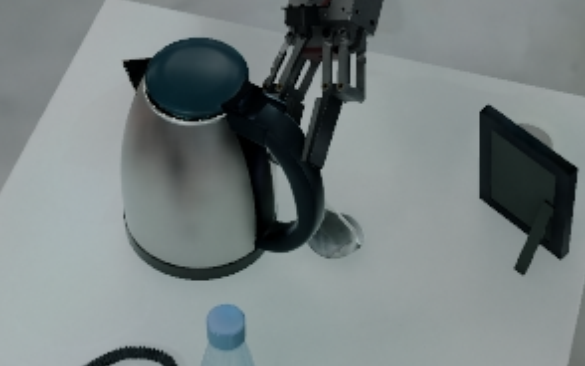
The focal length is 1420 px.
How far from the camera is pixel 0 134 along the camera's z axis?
257.9cm

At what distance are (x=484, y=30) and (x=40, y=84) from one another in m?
0.855

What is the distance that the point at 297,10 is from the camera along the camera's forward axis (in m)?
1.287

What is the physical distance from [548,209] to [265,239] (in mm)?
277

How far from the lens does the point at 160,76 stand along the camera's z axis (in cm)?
129.4

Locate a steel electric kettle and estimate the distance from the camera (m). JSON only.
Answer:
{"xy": [201, 98], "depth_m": 1.278}

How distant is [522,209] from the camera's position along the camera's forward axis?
4.697 feet

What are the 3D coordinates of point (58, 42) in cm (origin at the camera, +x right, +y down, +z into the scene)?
(-44.7, -26.8, 273.2)

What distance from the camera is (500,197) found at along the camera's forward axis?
145.2 centimetres

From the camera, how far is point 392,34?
2.754 m

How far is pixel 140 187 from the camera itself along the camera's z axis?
134.1cm

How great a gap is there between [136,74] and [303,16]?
0.593ft

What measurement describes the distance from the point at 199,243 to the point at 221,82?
0.170 meters

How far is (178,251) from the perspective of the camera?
137.9 cm

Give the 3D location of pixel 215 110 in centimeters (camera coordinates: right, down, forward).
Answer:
(-6.9, -6.5, 127.6)
